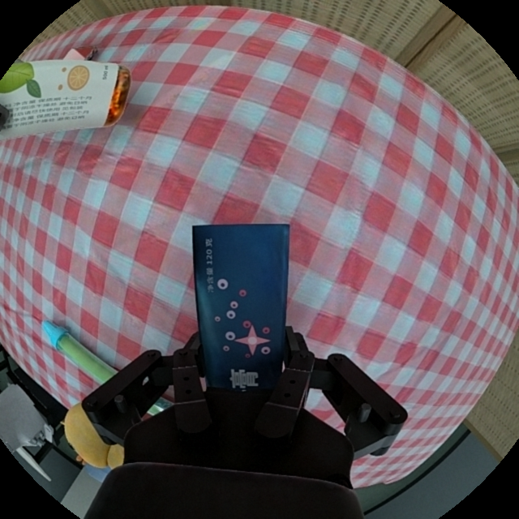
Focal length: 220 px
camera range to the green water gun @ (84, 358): 18 centimetres.
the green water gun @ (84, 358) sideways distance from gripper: Left 20 centimetres.
